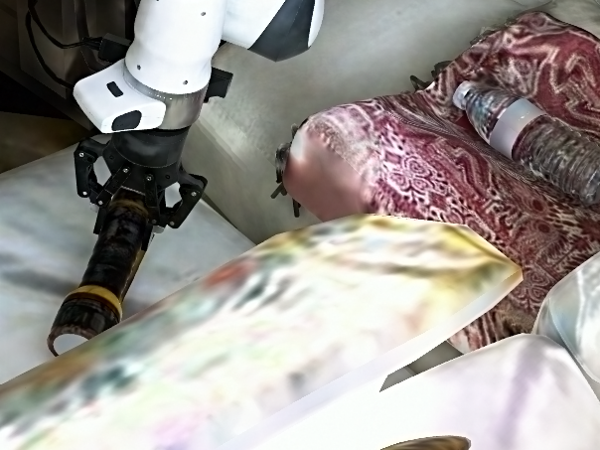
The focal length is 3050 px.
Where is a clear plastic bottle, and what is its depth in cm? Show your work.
Pixel: (563, 146)
Opposite edges: (522, 165), (552, 117)
Apparent size = √((552 − 522)² + (165 − 117)²) = 57 px
Real size ≈ 6.1 cm
Distance from the camera = focal length × real size / apparent size = 3050 × 6.1 / 57 = 326.4 cm
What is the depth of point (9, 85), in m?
3.967
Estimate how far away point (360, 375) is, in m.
2.590
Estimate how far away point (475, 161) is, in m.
3.166
